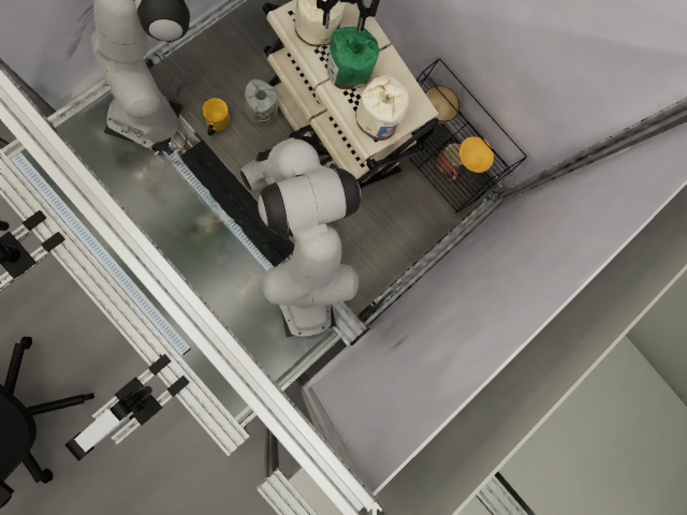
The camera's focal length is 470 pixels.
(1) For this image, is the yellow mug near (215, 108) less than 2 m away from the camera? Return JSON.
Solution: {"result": true}
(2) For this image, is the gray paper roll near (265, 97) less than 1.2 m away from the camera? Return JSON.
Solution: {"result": false}
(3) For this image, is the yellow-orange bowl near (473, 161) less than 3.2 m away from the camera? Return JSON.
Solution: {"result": true}
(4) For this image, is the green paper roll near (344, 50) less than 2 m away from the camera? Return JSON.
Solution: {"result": true}
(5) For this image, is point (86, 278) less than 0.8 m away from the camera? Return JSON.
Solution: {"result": false}
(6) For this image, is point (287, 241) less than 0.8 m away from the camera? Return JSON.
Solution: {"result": false}
